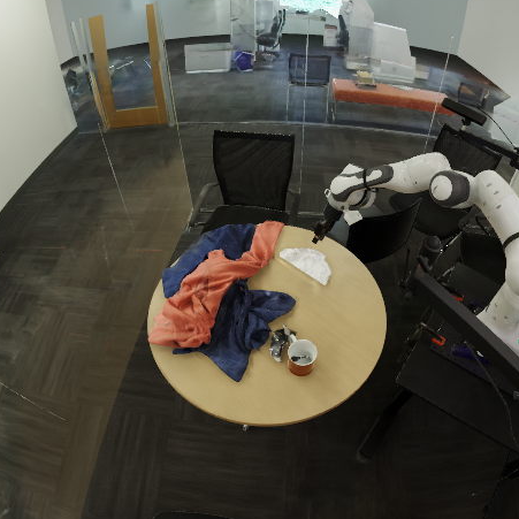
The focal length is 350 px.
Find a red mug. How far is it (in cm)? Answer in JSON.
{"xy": [303, 368], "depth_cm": 107.9}
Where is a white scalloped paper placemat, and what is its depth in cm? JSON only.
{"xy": [308, 262], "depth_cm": 143.2}
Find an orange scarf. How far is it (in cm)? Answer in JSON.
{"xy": [208, 290], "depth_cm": 122.5}
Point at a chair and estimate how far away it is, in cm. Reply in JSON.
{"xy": [242, 165], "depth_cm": 188.8}
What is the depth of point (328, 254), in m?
1.478
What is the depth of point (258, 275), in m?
1.398
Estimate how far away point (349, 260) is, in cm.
145.8
